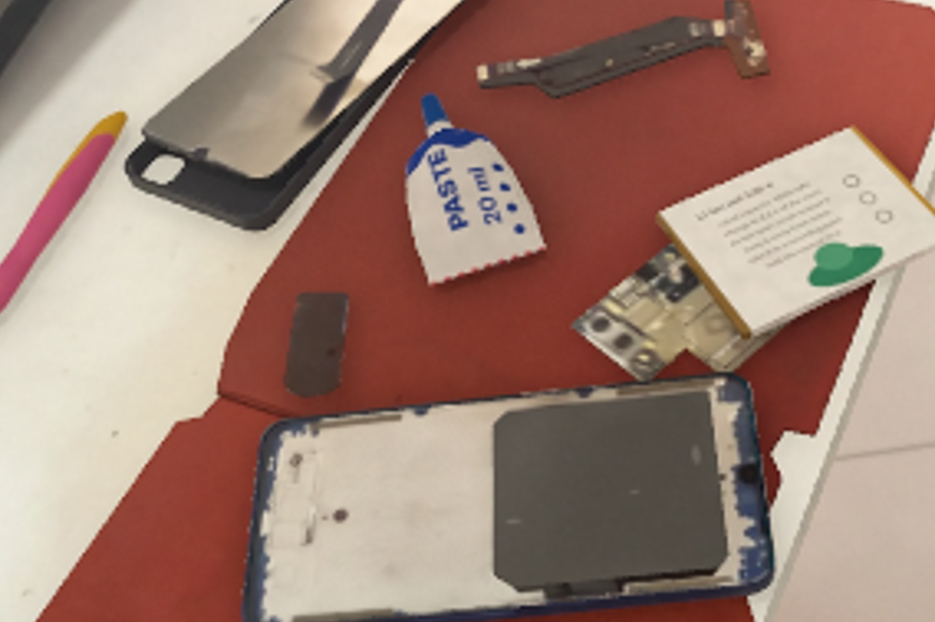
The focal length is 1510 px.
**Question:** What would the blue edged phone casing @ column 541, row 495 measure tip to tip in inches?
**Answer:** 6.3

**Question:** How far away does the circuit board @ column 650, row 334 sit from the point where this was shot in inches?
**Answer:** 20.2

